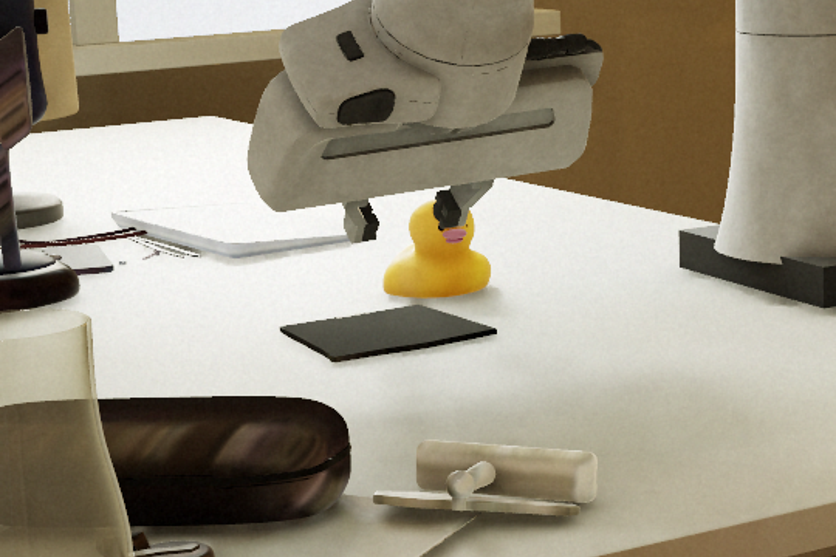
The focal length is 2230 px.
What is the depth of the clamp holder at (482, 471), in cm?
99.7
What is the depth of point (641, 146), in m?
2.947
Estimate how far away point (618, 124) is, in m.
2.922
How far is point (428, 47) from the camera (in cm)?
117.5
